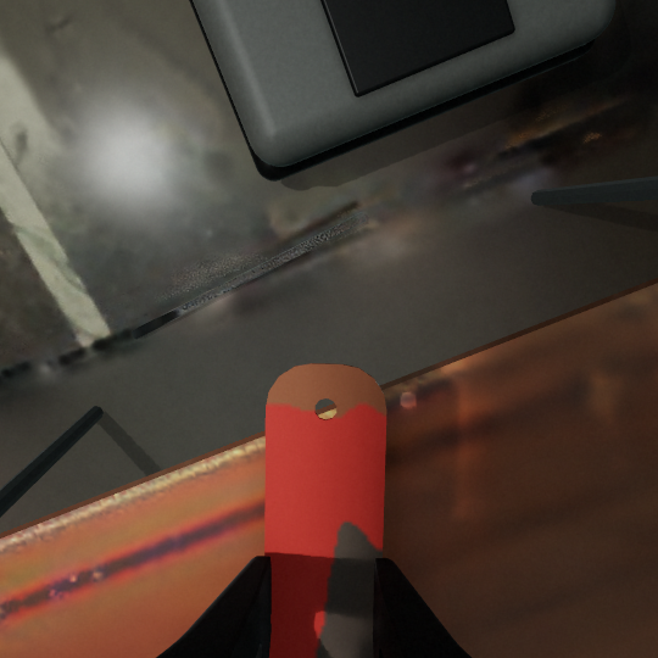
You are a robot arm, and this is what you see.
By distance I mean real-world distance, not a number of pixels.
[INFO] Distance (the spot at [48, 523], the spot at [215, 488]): 40 mm.
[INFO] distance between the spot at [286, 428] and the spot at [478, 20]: 728 mm.
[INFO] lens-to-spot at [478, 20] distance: 705 mm.
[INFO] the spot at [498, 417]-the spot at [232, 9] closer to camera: The spot at [498, 417].
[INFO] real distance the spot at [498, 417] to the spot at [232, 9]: 700 mm.
